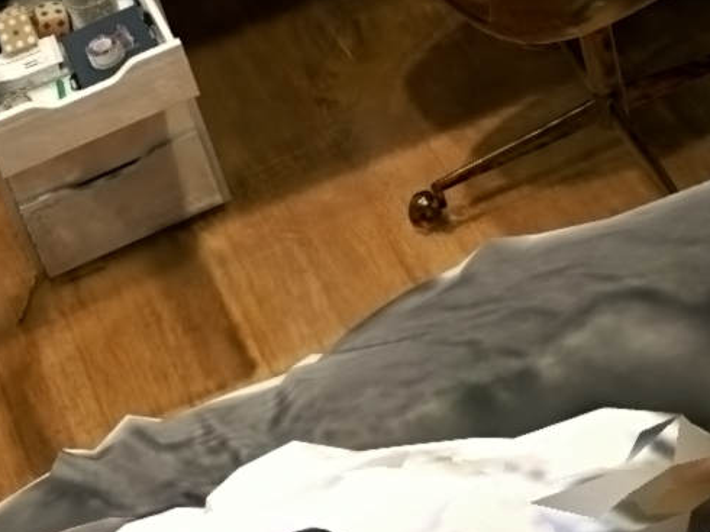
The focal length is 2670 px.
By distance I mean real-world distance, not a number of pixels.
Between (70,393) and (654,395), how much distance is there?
165.6 centimetres

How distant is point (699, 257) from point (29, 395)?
164.7 cm

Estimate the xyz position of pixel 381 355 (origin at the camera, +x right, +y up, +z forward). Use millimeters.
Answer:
(31, -103, 3059)

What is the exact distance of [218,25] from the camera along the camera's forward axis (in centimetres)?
501.0

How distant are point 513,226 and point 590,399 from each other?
4.927 feet

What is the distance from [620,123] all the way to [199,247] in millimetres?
755

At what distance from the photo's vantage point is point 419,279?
14.304 feet

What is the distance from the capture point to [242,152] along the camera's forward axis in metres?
4.71

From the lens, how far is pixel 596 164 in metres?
4.46

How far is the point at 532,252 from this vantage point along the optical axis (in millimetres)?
3148

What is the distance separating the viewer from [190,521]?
2810 mm

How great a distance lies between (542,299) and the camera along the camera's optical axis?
3.03m

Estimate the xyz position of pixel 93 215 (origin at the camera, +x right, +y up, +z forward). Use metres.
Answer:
(-0.443, 0.086, 4.506)

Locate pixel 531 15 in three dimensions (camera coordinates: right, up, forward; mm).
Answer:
(259, 368, 3952)

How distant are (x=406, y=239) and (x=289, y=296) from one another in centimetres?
21.8

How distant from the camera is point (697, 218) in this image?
3114 mm

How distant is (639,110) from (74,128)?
105.1 cm

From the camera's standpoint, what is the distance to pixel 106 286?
453.5 centimetres
